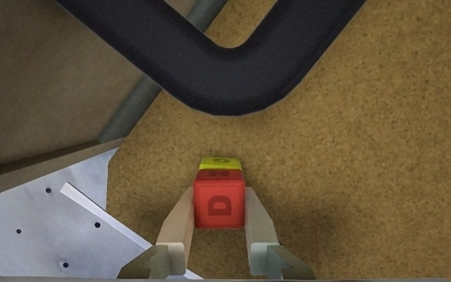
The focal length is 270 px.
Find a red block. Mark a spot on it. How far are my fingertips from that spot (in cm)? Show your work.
Where the fingertips would meet: at (220, 196), depth: about 20.1 cm
Red block: at (215, 199), depth: about 17.5 cm
Forward = object depth - fingertip depth = 17.5 - 20.1 = -2.6 cm
Right of the fingertips: about -0.2 cm
Down from the fingertips: about -0.4 cm
Straight-line distance = sqrt(forward^2 + right^2 + down^2) = sqrt((-2.6)^2 + (-0.2)^2 + (-0.4)^2) = 2.6 cm
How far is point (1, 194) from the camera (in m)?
0.461
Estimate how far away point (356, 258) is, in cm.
25.9
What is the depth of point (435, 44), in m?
0.231
